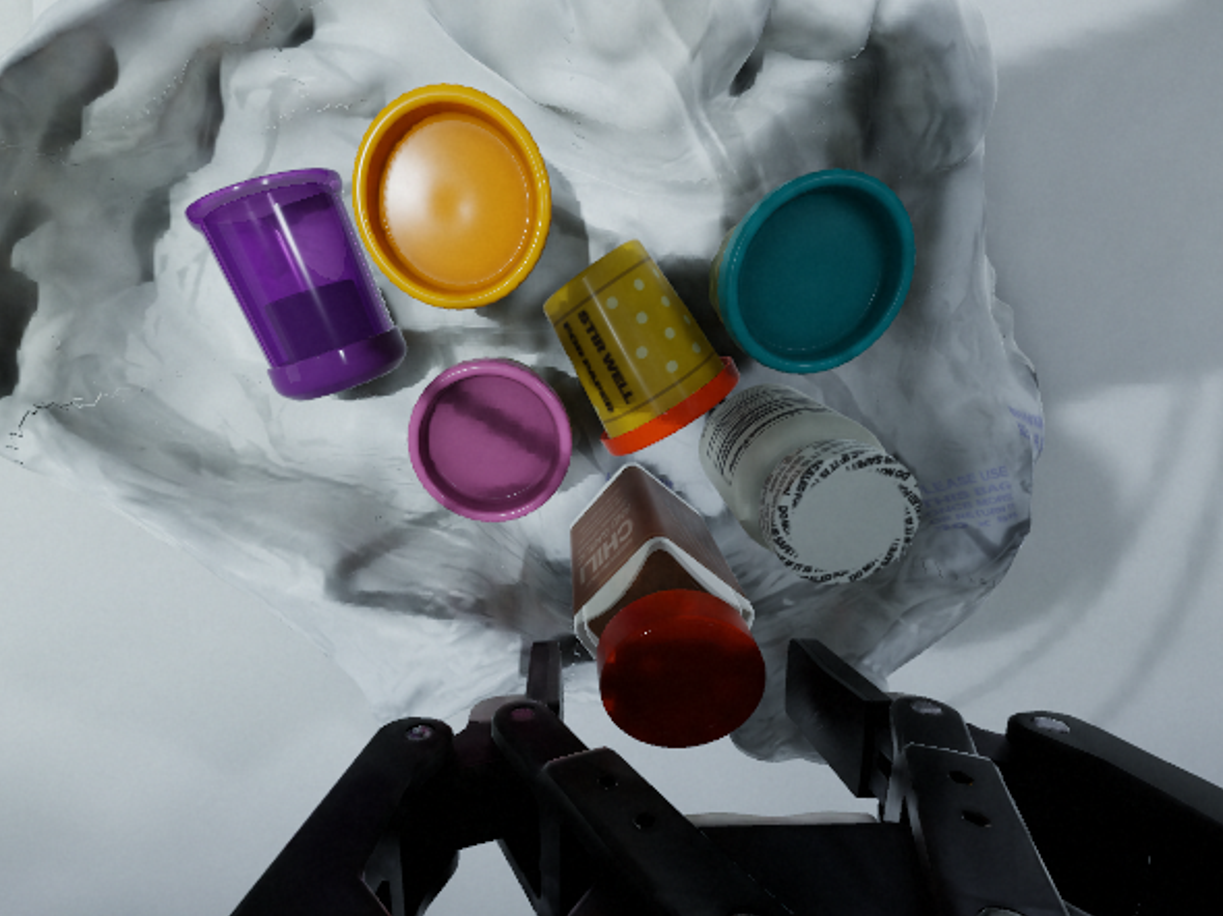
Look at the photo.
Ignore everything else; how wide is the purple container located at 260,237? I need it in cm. 4.1
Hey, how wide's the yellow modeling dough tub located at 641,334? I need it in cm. 4.0
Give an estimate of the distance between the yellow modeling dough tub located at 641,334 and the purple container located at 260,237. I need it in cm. 11.1
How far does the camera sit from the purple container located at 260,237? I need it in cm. 15.5
